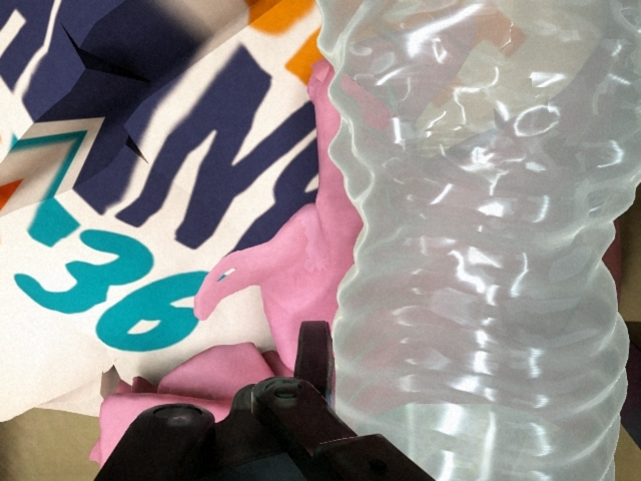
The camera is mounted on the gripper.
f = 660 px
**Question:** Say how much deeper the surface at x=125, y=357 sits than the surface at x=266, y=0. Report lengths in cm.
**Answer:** 4.9

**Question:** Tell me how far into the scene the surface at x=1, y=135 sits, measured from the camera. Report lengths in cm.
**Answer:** 17.0

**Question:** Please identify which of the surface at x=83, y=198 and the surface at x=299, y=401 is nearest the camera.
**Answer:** surface at x=299, y=401

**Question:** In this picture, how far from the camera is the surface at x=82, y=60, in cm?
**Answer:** 15.5

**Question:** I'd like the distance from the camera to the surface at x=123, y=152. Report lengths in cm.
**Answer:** 16.0

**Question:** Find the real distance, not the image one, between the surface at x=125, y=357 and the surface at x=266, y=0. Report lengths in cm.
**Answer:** 12.5

